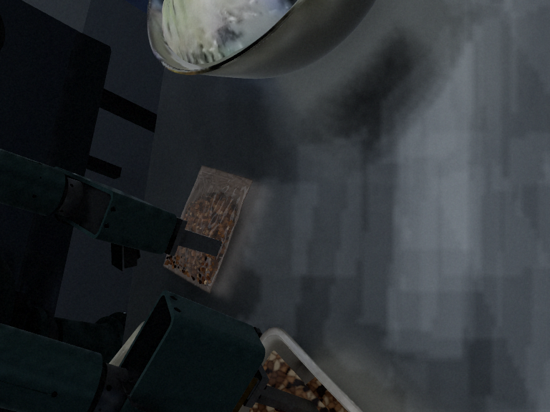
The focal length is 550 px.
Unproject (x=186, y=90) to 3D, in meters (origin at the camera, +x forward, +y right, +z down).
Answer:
(0.802, -0.129, -0.169)

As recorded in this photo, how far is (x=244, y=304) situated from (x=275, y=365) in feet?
0.452

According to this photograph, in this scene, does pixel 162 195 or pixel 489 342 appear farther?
pixel 162 195

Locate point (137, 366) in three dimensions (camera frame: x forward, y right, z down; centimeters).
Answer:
(36.1, -9.0, 10.6)

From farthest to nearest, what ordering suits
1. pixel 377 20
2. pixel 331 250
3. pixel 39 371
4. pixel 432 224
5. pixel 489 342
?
pixel 377 20, pixel 331 250, pixel 432 224, pixel 489 342, pixel 39 371

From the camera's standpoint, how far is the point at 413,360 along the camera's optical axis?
0.442 metres

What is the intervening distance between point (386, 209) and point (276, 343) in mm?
156

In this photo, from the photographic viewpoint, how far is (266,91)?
0.674 metres

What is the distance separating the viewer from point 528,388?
0.379 m

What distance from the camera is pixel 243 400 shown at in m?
0.387

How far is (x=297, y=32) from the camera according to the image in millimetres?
500

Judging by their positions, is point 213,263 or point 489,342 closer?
point 489,342

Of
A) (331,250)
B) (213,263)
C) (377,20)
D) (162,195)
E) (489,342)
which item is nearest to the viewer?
(489,342)

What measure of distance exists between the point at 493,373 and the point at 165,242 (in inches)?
12.20

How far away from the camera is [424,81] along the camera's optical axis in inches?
20.34

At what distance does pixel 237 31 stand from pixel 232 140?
7.67 inches

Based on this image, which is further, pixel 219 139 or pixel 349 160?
pixel 219 139

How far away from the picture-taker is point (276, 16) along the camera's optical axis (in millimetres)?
493

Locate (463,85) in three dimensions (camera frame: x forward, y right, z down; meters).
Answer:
(0.486, 0.167, -0.107)

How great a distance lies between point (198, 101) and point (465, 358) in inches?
20.08

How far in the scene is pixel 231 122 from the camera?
704 millimetres

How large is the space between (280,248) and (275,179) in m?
0.083

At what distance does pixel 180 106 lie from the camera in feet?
2.622
